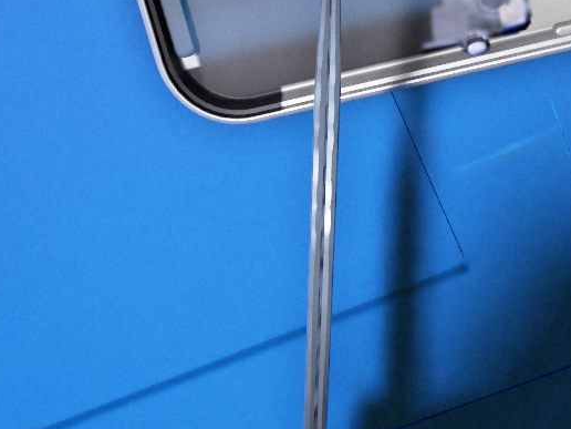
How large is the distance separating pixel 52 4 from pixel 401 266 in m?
0.063

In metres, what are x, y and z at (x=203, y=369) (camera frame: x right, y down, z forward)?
(-0.013, 0.025, 0.177)

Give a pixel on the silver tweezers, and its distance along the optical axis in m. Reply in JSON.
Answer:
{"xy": [319, 386], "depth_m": 0.132}

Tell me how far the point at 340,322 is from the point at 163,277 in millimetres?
28

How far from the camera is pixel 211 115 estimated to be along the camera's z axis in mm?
154

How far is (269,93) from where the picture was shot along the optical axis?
15.7 centimetres

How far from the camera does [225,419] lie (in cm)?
18.0

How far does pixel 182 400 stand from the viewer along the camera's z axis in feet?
0.588

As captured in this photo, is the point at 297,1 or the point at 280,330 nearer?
the point at 297,1

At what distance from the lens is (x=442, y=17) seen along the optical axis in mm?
152

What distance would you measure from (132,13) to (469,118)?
0.050m

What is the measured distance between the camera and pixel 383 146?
0.161 metres

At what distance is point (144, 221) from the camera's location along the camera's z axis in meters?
0.168

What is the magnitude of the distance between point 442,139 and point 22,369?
0.077 metres

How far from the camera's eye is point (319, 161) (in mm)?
125

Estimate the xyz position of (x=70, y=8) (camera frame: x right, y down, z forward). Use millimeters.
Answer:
(-30, -29, 157)
